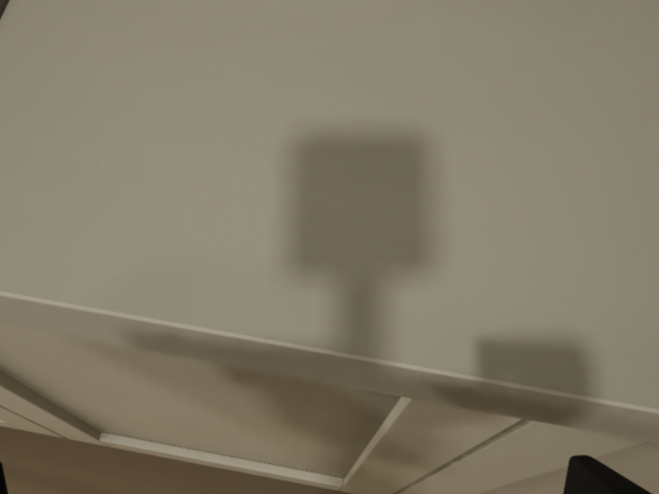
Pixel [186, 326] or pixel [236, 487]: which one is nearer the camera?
pixel [186, 326]
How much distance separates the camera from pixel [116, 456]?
approx. 104.8 cm
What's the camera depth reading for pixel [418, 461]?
approx. 56.6 cm
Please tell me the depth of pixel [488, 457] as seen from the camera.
approx. 48.8 cm
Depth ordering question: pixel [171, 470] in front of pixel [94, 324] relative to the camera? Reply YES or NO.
NO
